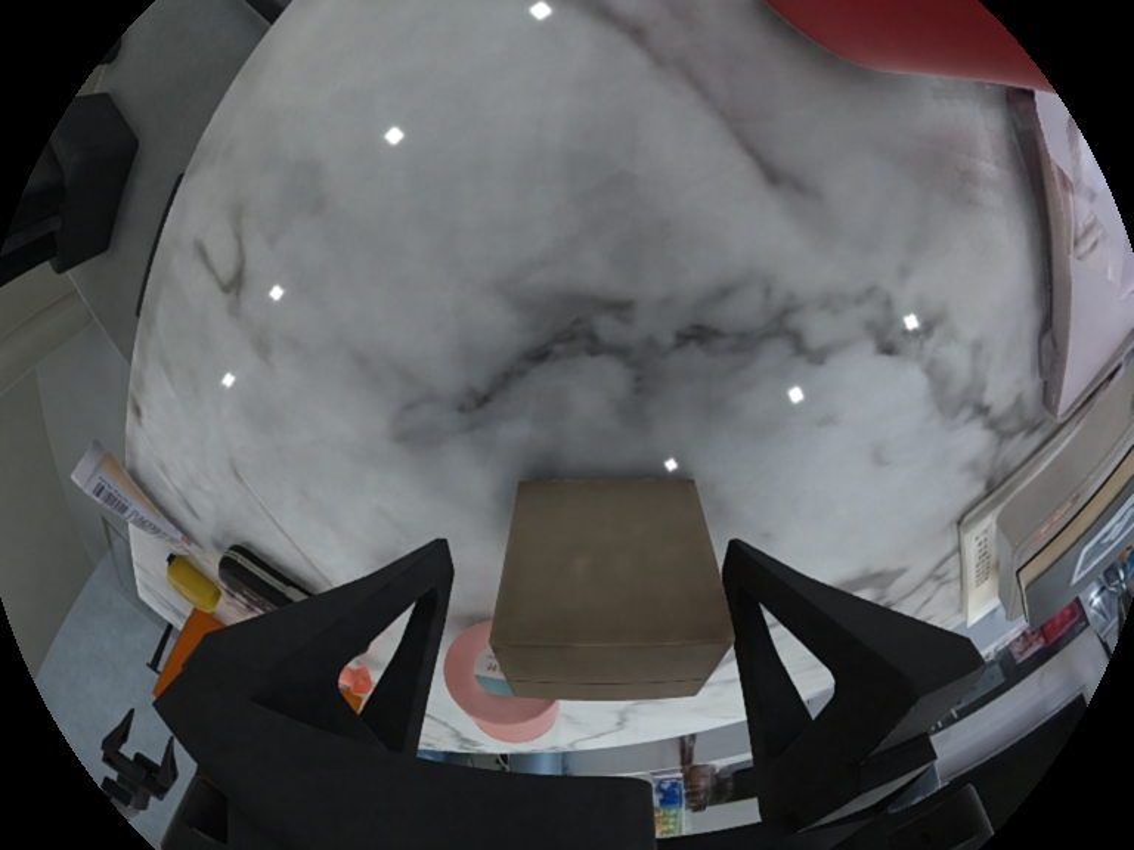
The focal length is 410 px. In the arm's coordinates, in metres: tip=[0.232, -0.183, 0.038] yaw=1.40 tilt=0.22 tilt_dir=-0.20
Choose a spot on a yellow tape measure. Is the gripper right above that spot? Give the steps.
Yellow tape measure: pixel (176, 573)
Spot straight below the gripper: (588, 504)
Offset right in the picture ≈ -0.297 m
Offset up in the picture ≈ -0.091 m
Picture right, in the arm's axes = (cos(yaw), sin(yaw)) = (cos(1.40), sin(1.40)) = (0.170, 0.985)
Picture up, in the arm's axes = (-sin(yaw), cos(yaw)) = (-0.985, 0.170)
Move = offset right × picture right + offset up × picture up = -0.297 × (0.170, 0.985) + (-0.091) × (-0.985, 0.170) = (0.039, -0.308) m
Target = tip + move = (0.232, -0.183) + (0.039, -0.308) = (0.271, -0.491) m
Length of the move = √(0.039² + (-0.308)²) = 0.310 m
Lined up (within 0.02 m)? 0.310 ≥ 0.02, so no
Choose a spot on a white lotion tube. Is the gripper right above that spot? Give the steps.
White lotion tube: pixel (117, 489)
Spot straight below the gripper: (588, 504)
Offset right in the picture ≈ -0.276 m
Offset up in the picture ≈ -0.003 m
Picture right, in the arm's axes = (cos(yaw), sin(yaw)) = (cos(1.40), sin(1.40)) = (0.170, 0.985)
Picture up, in the arm's axes = (-sin(yaw), cos(yaw)) = (-0.985, 0.170)
Move = offset right × picture right + offset up × picture up = -0.276 × (0.170, 0.985) + (-0.003) × (-0.985, 0.170) = (-0.044, -0.272) m
Target = tip + move = (0.232, -0.183) + (-0.044, -0.272) = (0.188, -0.455) m
Length of the move = √((-0.044)² + (-0.272)²) = 0.276 m
Lined up (within 0.02 m)? 0.276 ≥ 0.02, so no
